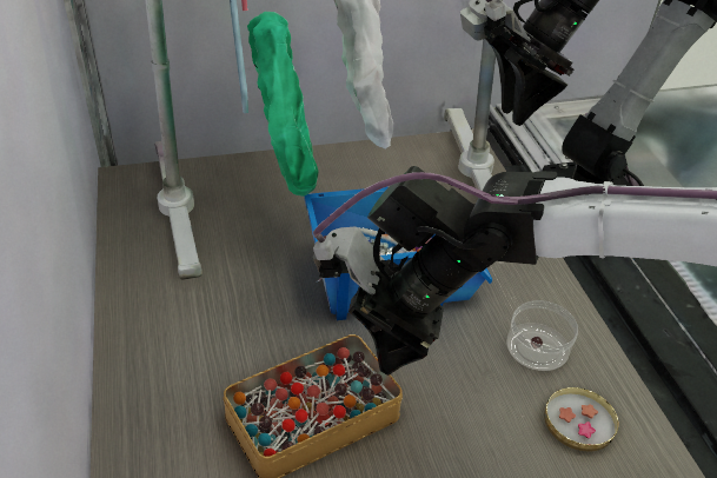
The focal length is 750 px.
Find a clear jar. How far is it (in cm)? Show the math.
Pixel: (529, 352)
Endpoints: (531, 368), (552, 302)
Size in pixels = √((552 − 531)² + (368 − 302)²) = 69 px
Actual size ≈ 9.5 cm
Distance = focal length × actual size ÷ size in pixels = 750 × 9.5 ÷ 69 = 103.3 cm
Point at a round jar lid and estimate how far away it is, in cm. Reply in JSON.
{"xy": [603, 429], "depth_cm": 91.0}
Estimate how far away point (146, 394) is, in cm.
95.5
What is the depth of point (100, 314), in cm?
105.7
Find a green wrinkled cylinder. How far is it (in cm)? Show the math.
Pixel: (272, 78)
Endpoints: (264, 11), (301, 196)
Size in pixels = √((301 − 264)² + (196 − 11)²) = 189 px
Actual size ≈ 24.9 cm
Distance = focal length × actual size ÷ size in pixels = 750 × 24.9 ÷ 189 = 98.8 cm
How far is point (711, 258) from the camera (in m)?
0.611
